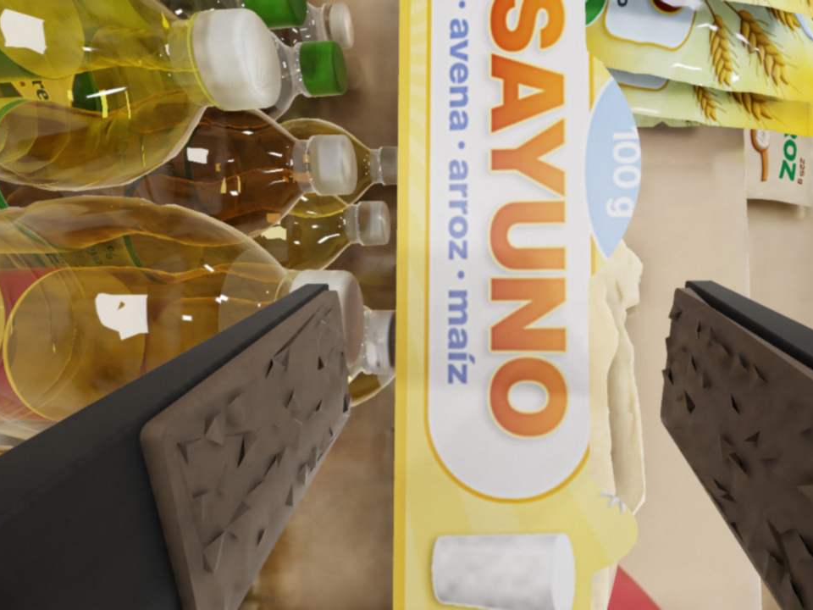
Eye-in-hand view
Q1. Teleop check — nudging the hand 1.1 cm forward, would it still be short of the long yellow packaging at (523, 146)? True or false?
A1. True

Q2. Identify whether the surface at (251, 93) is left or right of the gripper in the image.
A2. Left

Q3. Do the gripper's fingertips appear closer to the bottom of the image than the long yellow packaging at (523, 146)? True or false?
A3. True

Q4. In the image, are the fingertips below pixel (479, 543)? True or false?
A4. False

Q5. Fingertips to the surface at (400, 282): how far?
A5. 2.8 cm

